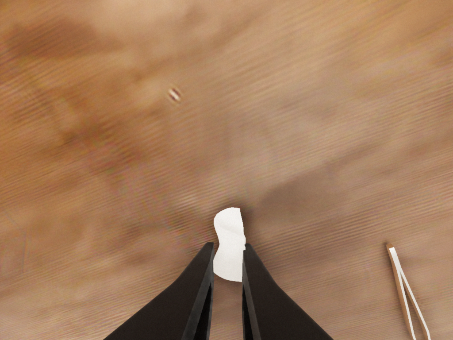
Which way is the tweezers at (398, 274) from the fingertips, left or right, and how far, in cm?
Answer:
7.4 cm to the right
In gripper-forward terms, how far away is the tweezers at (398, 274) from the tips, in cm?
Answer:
approximately 0.6 cm
